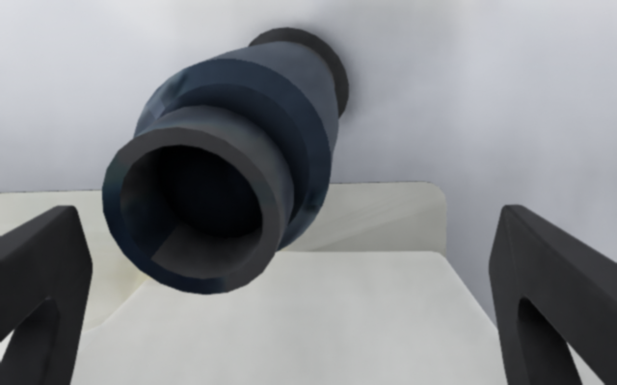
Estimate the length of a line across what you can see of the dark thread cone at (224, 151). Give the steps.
True span ≈ 3.7 cm
Endpoints: (145, 104), (320, 208)
Apparent span = √((320 − 145)² + (208 − 104)²) = 204 px
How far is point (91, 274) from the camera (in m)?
0.105
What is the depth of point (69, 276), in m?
0.095
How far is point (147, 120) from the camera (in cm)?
11.2
